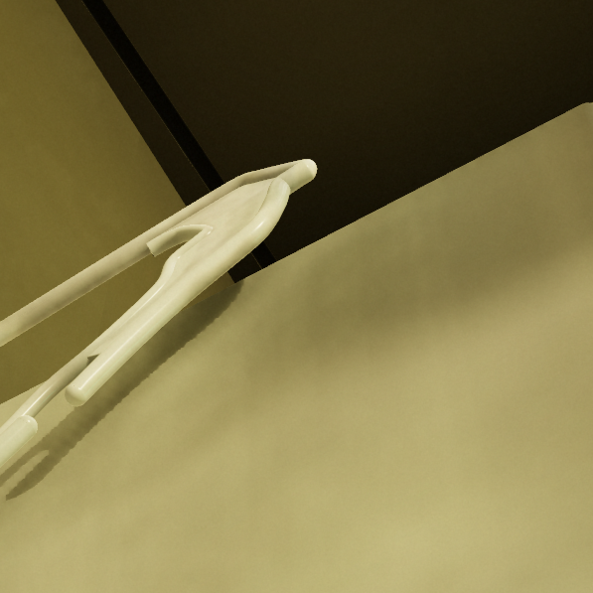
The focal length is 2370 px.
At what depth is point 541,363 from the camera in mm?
541

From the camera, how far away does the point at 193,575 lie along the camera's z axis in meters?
0.539

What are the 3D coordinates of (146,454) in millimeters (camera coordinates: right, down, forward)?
(-39, 41, 616)

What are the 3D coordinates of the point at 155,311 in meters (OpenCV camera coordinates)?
(-0.039, 0.004, 0.652)

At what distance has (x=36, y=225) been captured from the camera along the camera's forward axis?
91.64 inches

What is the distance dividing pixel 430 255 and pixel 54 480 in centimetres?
11.7

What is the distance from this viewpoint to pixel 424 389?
56.1cm

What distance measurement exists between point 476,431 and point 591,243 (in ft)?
0.255

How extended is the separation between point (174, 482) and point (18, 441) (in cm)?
5.7

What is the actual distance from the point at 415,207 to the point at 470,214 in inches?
1.17

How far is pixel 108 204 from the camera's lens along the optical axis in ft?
8.562

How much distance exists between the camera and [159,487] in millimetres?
593

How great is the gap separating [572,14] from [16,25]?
67.2 centimetres

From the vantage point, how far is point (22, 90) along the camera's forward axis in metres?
2.514

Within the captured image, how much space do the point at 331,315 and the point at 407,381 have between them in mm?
66

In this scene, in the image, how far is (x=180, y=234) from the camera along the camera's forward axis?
2.298 feet

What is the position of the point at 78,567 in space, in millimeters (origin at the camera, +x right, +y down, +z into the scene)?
(-53, 66, 576)

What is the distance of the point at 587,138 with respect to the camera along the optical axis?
0.646 m
